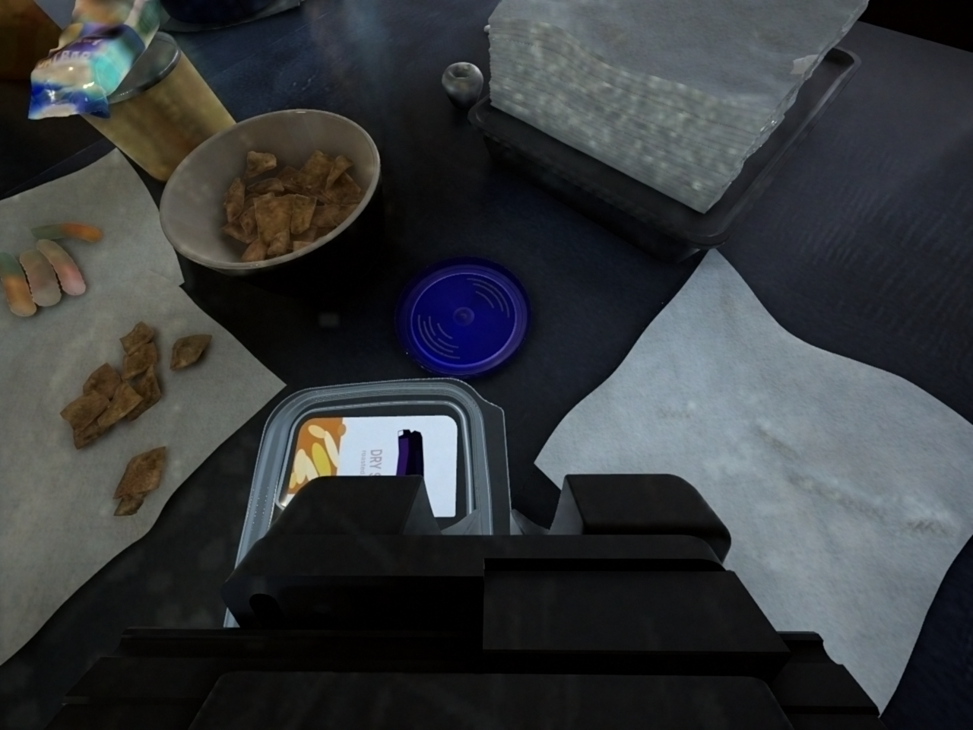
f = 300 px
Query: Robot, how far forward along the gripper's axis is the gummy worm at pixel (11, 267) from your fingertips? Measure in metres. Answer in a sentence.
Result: In the gripper's forward direction, the gap from the tips to the gummy worm at pixel (11, 267) measures 0.115 m.
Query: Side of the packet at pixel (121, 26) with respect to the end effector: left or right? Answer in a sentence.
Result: To reach the packet at pixel (121, 26), the hand has to go left.
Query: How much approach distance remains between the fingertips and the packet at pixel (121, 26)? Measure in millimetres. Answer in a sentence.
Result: Depth-wise, along the approach, the packet at pixel (121, 26) lies in front of the fingers by 164 mm.
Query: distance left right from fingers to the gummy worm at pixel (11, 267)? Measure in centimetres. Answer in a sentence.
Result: Laterally, the gummy worm at pixel (11, 267) lies away from the gripper tips by 34.6 cm to the left.
